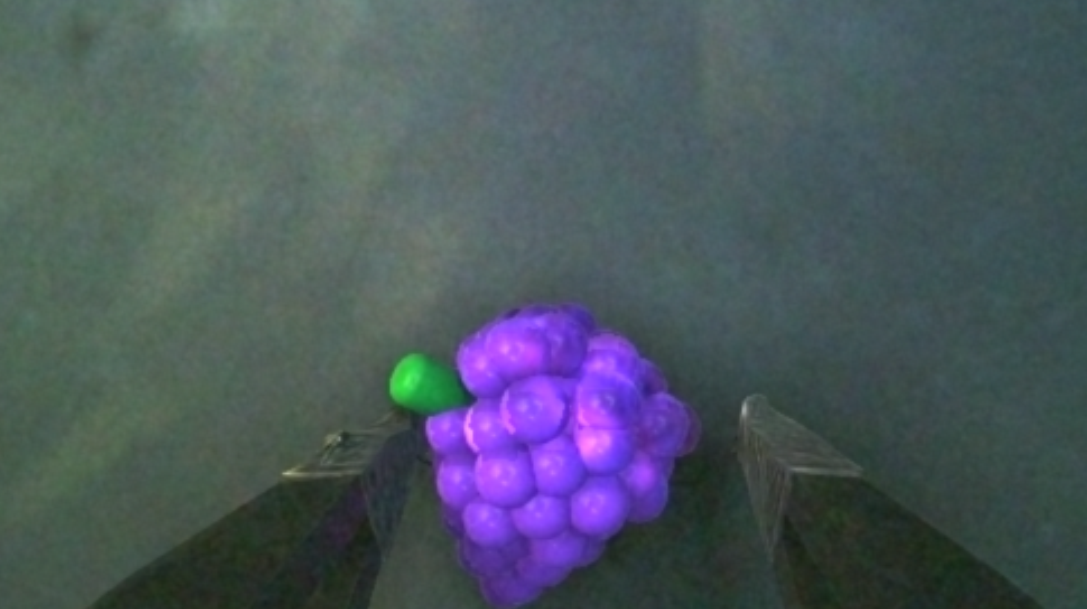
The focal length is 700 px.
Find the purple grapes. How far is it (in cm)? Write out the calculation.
Position in the image: (541, 464)
Edge pixels: (439, 492), (667, 388)
Span in pixels = sqrt((667 - 439)^2 + (492 - 388)^2) = 251 px
Actual span: about 4.5 cm
Distance = focal length * actual span / span in pixels = 700 * 4.5 / 251 = 12.5 cm
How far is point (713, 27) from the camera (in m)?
0.158
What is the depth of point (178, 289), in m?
0.161
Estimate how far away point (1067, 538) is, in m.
0.166
